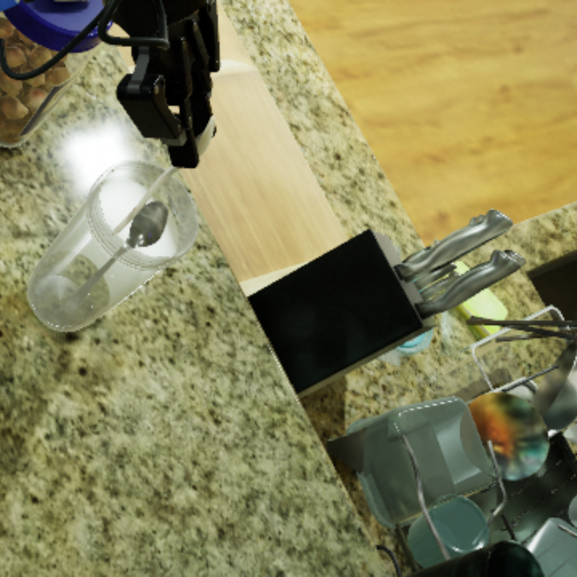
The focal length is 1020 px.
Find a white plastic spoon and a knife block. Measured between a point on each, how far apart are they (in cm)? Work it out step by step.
White plastic spoon: pixel (127, 220), depth ≈ 86.3 cm
Knife block: pixel (305, 314), depth ≈ 116.0 cm
Offset across the image ≈ 18.9 cm
Depth offset = 116.0 - 86.3 = 29.7 cm
Total distance = √(offset across the image² + depth offset²) = √(18.9² + 29.7²) = 35.2 cm
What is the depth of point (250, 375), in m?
1.09
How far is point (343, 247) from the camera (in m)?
1.15
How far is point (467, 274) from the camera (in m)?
1.12
